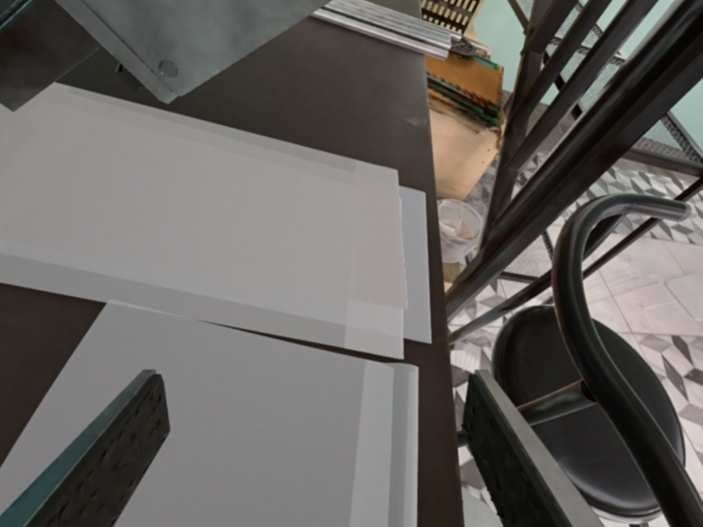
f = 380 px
range the silver metal rod at column 348, row 22 to the flat panel at column 113, row 286	409 mm.
the flat panel at column 113, row 286 depth (from camera)	203 mm.
depth of the silver metal rod at column 348, row 22	453 mm.
